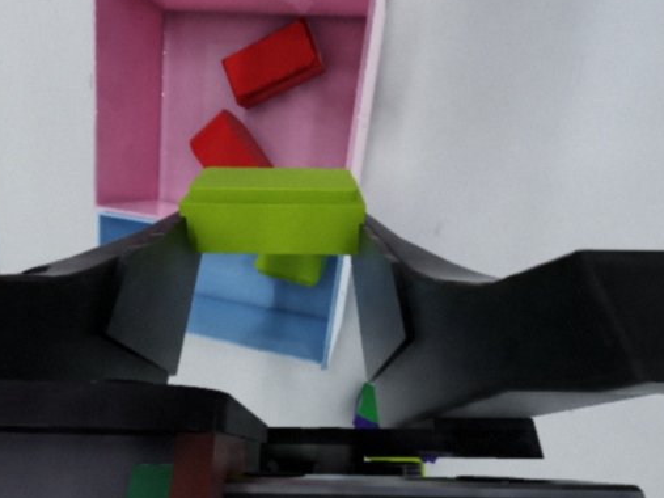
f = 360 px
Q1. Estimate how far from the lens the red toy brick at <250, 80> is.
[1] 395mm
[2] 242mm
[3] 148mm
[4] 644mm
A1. 2

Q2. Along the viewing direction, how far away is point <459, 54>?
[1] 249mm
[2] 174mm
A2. 1

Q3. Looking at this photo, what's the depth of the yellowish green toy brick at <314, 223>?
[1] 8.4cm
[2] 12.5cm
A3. 2

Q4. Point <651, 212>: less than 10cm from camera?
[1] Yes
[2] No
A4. 2

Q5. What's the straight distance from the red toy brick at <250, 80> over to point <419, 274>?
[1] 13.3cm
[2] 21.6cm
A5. 2

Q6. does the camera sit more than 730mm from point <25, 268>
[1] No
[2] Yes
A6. 1

